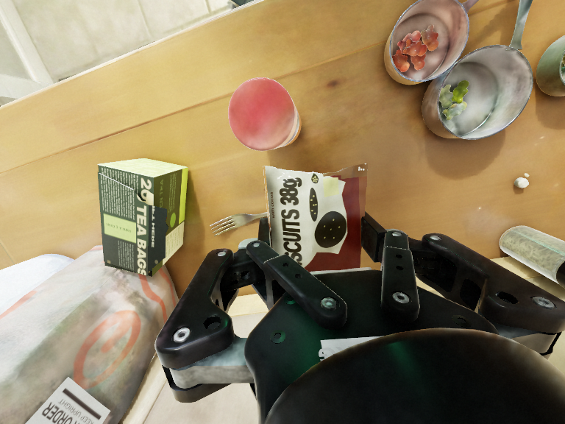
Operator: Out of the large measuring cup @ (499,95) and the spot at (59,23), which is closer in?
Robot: the large measuring cup @ (499,95)
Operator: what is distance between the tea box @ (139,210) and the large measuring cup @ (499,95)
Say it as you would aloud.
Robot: forty-three centimetres
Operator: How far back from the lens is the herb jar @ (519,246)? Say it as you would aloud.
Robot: twenty-seven centimetres
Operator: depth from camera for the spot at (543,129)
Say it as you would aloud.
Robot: twenty-six centimetres
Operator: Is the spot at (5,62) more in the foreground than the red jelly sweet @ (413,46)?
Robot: no
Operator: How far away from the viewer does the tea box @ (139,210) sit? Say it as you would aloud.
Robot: twenty-six centimetres
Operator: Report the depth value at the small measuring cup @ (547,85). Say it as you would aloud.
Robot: twenty-three centimetres
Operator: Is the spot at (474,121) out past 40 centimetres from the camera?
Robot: no
